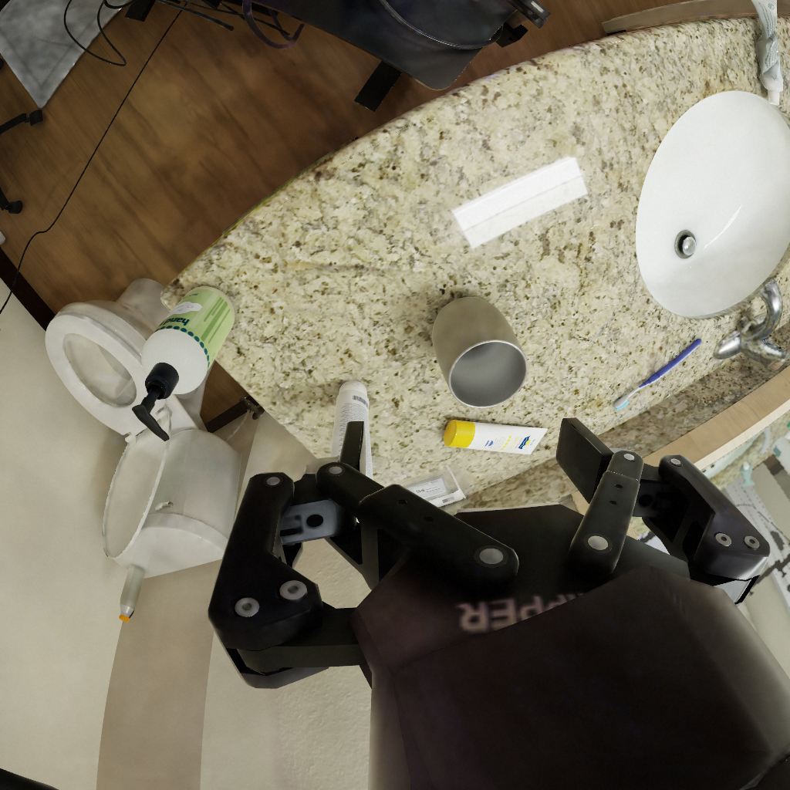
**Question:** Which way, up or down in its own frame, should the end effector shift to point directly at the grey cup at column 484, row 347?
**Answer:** down

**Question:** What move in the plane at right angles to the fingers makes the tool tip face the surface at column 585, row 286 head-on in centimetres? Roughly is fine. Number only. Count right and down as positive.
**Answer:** (21, -5)

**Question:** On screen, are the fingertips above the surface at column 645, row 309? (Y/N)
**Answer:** N

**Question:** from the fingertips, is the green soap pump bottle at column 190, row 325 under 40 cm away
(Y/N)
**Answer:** Y

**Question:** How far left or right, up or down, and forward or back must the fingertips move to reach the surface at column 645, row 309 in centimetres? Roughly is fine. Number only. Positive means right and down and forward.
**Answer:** (32, -3, 29)

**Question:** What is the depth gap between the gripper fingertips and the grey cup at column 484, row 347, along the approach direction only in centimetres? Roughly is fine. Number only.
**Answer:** 27

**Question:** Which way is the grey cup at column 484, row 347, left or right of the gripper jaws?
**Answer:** right

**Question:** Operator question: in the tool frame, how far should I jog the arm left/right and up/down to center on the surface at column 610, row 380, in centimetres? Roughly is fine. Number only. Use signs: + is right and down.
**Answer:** (30, 8)

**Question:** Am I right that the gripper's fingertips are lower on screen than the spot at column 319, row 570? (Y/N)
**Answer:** N

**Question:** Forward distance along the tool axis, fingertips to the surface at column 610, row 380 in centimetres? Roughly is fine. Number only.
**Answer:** 33

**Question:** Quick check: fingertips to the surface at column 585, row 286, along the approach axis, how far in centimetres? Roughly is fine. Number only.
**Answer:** 27

